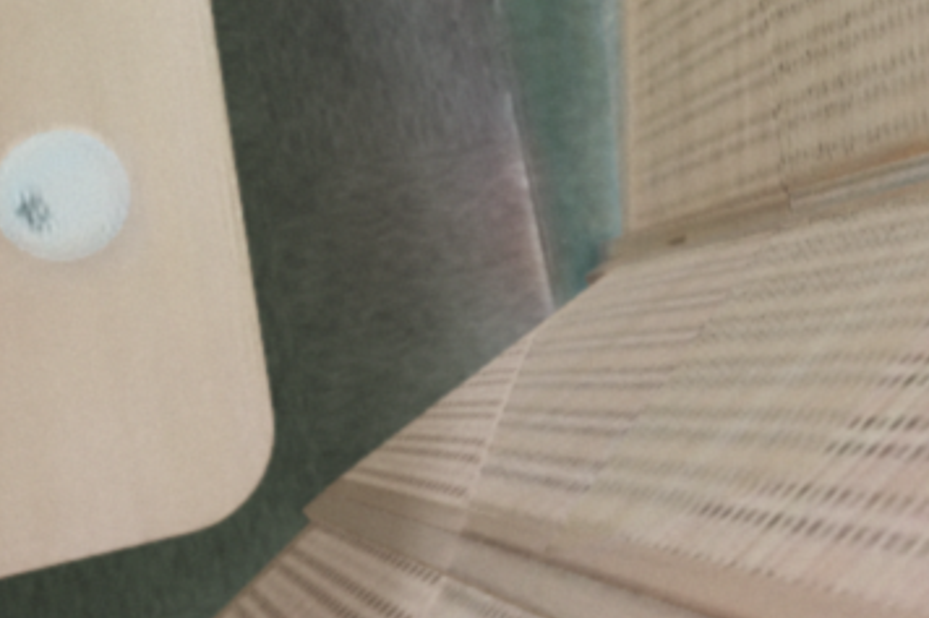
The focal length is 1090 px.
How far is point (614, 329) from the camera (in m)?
1.126
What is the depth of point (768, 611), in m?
0.517
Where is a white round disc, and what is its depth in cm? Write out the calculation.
Position in the image: (58, 196)
Opposite edges: (61, 131), (61, 260)
Size in the image = 260 - 131 = 129 px
Physical size: about 7.3 cm
Distance from the camera = focal length * physical size / size in the image = 1090 * 7.3 / 129 = 61.7 cm
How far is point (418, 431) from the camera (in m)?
1.286
